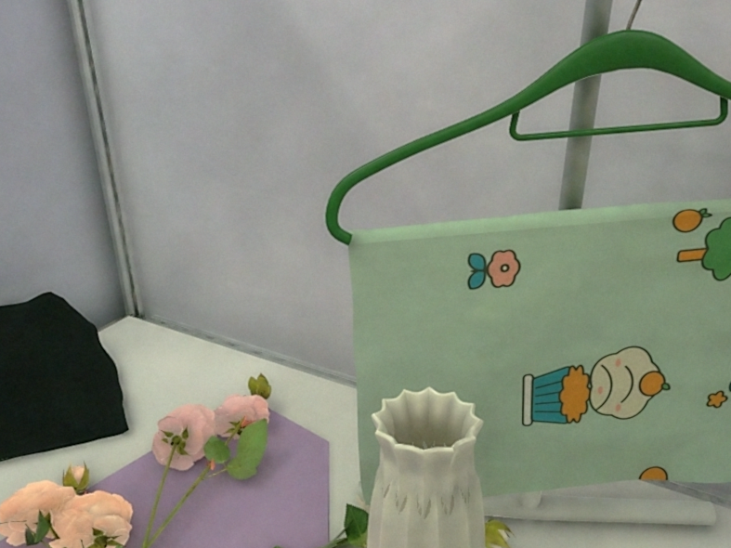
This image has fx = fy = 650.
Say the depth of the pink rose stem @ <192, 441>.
~0.718 meters
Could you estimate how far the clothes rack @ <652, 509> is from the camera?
~0.637 meters
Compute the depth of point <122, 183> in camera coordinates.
~1.027 meters
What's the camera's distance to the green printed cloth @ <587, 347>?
~0.514 meters
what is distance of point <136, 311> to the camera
~1.101 meters
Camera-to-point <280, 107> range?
~0.818 meters
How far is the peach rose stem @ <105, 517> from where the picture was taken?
~0.595 meters
